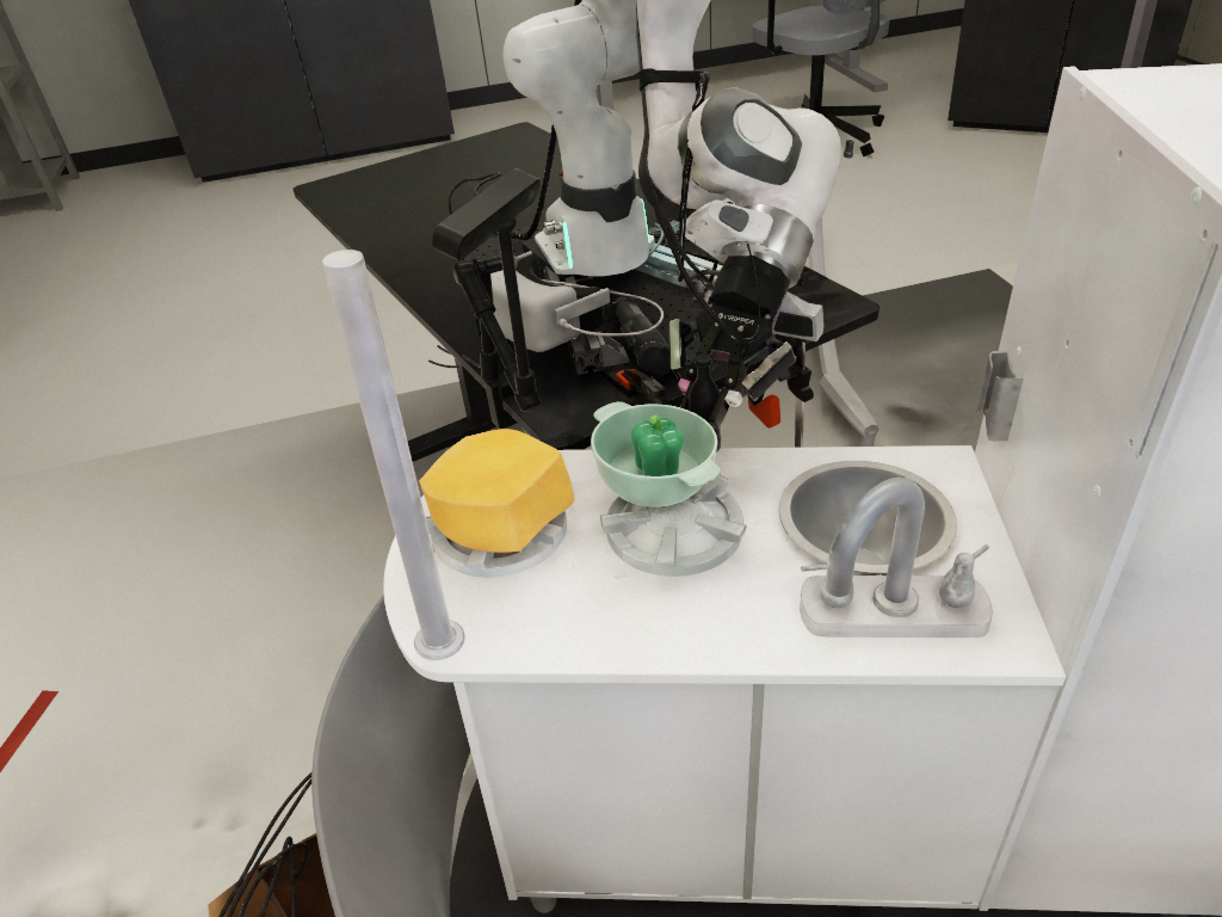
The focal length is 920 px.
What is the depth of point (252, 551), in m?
2.25
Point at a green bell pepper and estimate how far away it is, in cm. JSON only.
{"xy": [665, 453], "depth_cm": 85.9}
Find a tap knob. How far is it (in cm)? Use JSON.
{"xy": [962, 578], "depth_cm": 75.1}
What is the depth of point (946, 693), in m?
0.76
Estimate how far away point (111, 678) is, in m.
1.96
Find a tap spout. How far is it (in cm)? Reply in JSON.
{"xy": [849, 529], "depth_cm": 66.3}
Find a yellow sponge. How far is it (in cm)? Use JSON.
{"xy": [467, 480], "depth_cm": 85.0}
